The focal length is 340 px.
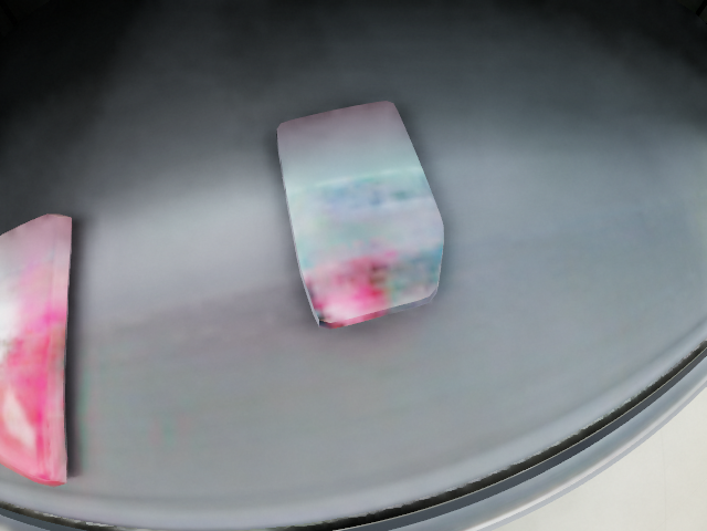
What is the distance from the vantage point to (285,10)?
0.132 metres

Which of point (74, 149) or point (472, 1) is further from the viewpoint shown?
point (472, 1)

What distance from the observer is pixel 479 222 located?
0.310ft

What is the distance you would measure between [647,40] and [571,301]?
28.5 centimetres

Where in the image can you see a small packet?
[397, 235]

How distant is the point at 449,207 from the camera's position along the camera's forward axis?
9.6 centimetres

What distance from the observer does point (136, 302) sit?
0.274 ft

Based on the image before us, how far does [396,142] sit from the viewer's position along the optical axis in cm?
9.4

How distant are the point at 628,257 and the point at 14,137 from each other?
292mm

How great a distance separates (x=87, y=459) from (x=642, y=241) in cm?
20.3

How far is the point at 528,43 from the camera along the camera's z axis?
0.131m

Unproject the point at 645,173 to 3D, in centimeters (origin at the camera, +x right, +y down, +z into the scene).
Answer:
(13.0, -4.1, 10.7)

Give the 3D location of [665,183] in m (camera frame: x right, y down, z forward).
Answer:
(0.145, -0.038, 0.106)

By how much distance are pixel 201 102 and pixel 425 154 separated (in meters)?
0.085

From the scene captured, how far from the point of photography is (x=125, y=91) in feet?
0.372

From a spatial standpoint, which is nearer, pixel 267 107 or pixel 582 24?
pixel 267 107

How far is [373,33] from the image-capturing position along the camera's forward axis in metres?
0.125

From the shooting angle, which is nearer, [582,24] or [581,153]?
[581,153]
